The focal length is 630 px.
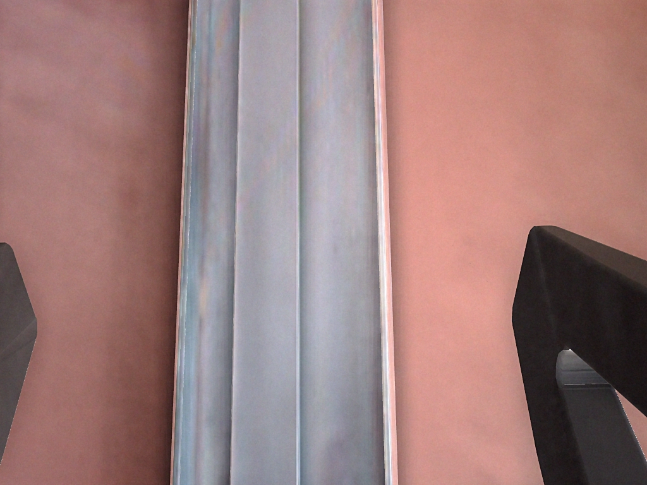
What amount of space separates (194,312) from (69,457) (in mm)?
34

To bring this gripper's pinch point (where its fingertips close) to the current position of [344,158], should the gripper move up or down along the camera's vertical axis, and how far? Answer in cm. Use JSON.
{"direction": "up", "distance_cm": 2.1}

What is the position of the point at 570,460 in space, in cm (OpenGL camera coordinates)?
(2.4, -2.1, -6.1)

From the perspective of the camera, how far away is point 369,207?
0.402ft

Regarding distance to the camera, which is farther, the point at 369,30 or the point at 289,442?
the point at 369,30

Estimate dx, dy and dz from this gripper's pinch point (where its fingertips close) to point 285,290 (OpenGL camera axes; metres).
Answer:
(0.000, -0.004, -0.038)

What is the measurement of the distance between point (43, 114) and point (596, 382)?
114 mm

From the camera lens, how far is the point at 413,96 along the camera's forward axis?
0.425ft

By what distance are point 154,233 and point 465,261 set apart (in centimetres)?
6.1

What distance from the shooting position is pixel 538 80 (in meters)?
0.130

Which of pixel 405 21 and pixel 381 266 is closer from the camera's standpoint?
pixel 381 266

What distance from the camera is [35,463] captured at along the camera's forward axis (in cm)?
11.5

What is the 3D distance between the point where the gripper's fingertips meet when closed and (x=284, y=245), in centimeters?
4.0

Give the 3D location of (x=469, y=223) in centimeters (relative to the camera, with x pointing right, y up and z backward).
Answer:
(2.9, 0.4, -12.4)

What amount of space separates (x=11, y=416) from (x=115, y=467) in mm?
44

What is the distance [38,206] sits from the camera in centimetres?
12.5

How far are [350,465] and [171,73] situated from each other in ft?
0.280

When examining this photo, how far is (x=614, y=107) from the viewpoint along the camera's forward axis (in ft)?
0.423

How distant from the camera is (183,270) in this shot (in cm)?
11.1

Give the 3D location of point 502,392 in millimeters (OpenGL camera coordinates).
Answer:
(33, -28, -117)

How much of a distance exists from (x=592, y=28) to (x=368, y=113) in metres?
0.052

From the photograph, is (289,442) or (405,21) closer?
(289,442)

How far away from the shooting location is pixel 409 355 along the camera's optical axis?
11.9cm

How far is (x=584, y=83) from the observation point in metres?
0.130

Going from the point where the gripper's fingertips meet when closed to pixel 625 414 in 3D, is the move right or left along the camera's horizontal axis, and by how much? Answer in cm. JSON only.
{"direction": "right", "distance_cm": 3.7}
